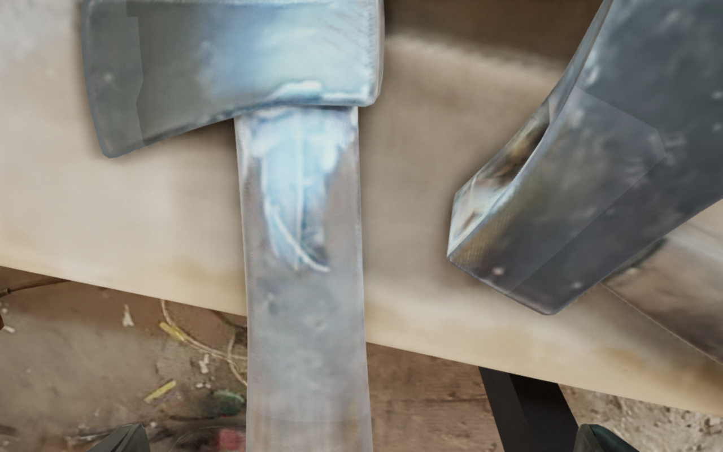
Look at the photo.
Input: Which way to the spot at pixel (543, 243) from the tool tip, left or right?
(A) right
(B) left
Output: (A) right
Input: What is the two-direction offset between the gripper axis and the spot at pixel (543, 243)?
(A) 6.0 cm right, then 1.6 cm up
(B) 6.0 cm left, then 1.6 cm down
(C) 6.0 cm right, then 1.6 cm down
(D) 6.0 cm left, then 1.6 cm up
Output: (C) 6.0 cm right, then 1.6 cm down
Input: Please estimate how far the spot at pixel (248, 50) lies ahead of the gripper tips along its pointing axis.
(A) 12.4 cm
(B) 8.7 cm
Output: (A) 12.4 cm
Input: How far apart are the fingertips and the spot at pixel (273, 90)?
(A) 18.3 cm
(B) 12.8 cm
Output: (B) 12.8 cm
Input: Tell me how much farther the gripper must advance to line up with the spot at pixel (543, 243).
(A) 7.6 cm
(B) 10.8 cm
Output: (B) 10.8 cm
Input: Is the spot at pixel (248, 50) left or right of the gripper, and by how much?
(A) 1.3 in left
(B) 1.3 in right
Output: (A) 1.3 in left
